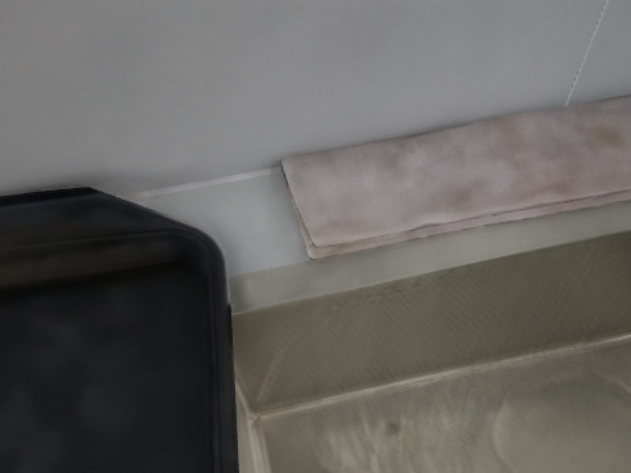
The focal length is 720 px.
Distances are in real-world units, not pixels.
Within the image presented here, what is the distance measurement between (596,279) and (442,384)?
5.96 inches

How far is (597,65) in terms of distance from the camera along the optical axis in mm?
430

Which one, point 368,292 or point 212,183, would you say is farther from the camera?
point 212,183

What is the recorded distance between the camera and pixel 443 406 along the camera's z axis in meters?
0.555

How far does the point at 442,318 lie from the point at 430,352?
0.056 meters

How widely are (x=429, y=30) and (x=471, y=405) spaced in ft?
0.994

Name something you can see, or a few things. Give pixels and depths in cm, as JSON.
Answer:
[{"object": "pink cloth", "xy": [338, 192], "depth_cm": 43.9}]

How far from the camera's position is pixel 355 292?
0.418 m

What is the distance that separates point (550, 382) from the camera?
56.0cm

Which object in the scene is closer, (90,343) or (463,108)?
(90,343)

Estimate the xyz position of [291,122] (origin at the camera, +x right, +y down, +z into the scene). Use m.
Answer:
(-0.014, -0.066, 0.421)

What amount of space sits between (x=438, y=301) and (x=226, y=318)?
5.67 inches

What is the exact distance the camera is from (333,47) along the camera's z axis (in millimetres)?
376

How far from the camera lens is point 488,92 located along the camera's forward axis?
0.433 metres

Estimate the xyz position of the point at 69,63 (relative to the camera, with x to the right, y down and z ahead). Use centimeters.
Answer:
(-11.8, -8.3, 35.1)

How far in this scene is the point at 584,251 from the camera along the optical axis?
0.439m

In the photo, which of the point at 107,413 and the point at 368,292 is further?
the point at 368,292

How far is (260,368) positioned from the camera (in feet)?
1.596
